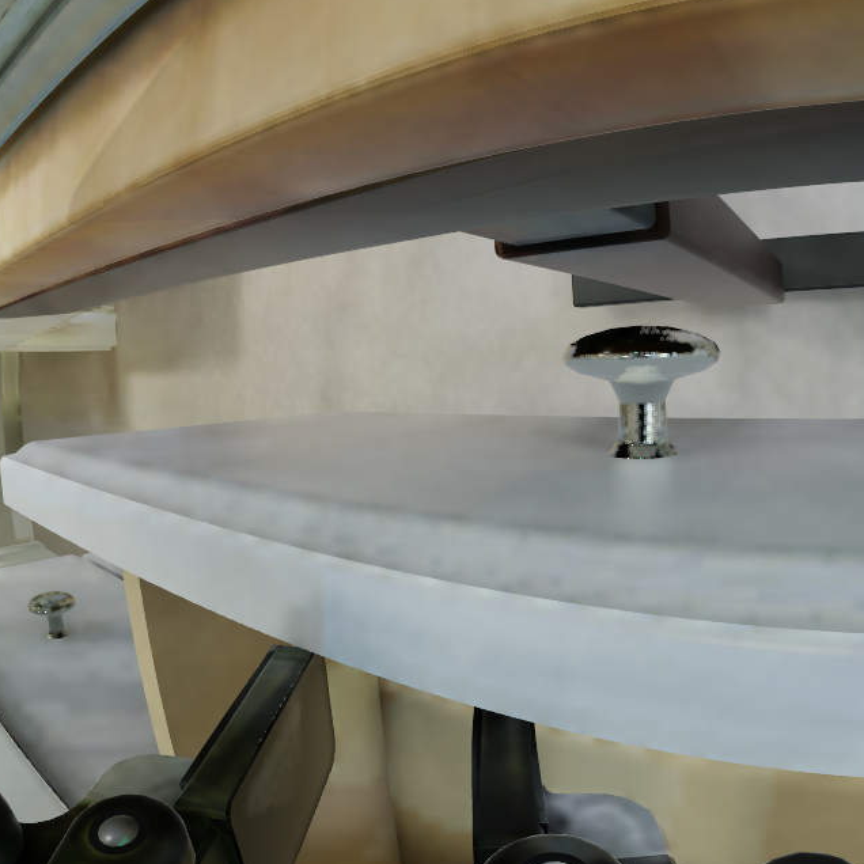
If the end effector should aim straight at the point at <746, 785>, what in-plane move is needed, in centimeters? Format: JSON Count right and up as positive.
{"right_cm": 9.0, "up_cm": -8.6}
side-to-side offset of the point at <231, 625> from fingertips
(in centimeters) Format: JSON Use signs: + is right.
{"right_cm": -7.1}
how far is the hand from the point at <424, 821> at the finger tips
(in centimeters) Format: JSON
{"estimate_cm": 20.3}
